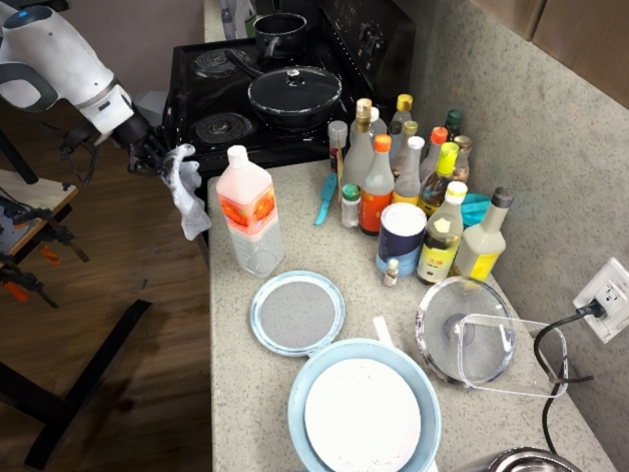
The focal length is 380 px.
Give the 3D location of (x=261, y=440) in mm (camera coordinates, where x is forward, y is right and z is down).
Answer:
(619, -85, 331)

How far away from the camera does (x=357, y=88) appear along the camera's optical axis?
114.5 centimetres

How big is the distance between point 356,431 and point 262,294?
12.41 inches

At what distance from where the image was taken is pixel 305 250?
2.875ft

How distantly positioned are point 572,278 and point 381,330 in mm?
330

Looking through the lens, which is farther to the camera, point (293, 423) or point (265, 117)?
point (265, 117)

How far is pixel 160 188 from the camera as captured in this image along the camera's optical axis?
92.46 inches

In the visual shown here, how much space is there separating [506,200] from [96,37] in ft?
7.836

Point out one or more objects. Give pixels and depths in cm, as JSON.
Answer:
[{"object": "light blue bowl", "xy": [412, 371], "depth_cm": 59.8}, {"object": "sauce bottle", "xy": [433, 265], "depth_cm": 74.0}, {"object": "pot", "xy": [273, 37], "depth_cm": 133.4}, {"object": "grey towel", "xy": [178, 189], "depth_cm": 76.9}]

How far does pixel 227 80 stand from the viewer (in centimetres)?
131.8

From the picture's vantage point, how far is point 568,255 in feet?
1.930

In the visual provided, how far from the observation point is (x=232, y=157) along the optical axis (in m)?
0.622

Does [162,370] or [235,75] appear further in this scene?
[162,370]

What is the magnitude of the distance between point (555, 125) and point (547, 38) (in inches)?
17.50

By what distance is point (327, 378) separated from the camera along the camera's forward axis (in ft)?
2.068

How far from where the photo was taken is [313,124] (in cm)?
107.6

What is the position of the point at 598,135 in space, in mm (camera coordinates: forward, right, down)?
(499, 373, -132)
